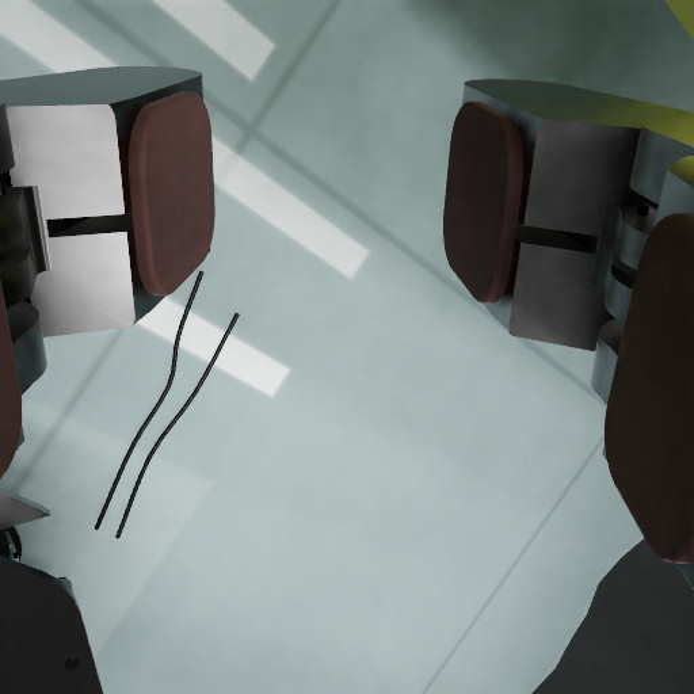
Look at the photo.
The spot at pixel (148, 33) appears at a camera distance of 787 mm.
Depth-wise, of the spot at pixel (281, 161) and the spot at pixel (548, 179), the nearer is the spot at pixel (548, 179).
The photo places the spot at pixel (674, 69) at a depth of 1081 mm.
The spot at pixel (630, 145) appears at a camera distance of 99 mm.
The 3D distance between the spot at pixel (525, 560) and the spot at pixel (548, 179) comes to 1291 mm.
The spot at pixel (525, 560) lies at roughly 1299 mm from the camera.
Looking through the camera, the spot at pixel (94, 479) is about 927 mm away.
